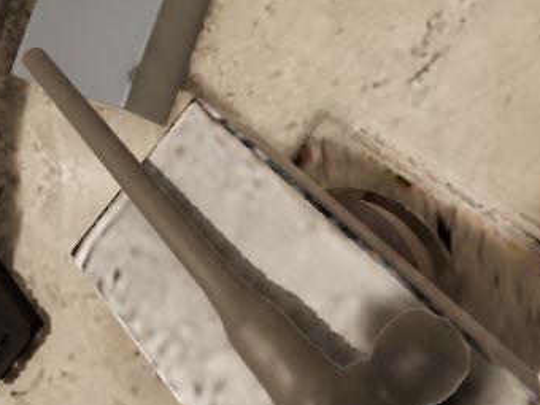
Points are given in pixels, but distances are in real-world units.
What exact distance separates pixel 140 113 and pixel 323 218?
0.722ft

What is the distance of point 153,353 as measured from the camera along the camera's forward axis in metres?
0.259

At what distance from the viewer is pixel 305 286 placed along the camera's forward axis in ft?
0.760

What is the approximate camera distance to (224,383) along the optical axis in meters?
0.242

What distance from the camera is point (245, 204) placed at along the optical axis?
0.818ft

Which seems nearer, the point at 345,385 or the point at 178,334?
the point at 345,385

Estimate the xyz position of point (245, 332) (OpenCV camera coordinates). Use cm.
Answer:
(-0.9, 4.9, 21.0)

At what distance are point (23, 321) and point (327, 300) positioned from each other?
0.308 m

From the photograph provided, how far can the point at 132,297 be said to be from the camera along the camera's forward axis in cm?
26.9

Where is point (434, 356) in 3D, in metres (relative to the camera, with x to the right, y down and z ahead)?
(0.052, 0.048, 0.172)

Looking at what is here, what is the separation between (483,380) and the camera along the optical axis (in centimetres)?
19.8

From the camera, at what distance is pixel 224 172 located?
0.842ft

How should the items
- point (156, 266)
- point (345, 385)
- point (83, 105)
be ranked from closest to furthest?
point (345, 385) → point (156, 266) → point (83, 105)

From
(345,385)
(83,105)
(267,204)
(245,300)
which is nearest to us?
(345,385)

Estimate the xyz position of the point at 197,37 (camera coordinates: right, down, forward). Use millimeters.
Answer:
(-57, -130, 430)

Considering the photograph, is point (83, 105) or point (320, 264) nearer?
point (320, 264)

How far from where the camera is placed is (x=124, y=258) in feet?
0.900

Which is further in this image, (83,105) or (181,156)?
(83,105)

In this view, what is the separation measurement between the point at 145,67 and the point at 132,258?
0.175 meters

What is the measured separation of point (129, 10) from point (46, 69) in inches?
4.52

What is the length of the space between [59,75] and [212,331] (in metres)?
0.167

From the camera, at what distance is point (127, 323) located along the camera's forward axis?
0.268 m

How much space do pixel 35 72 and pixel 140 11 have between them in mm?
112
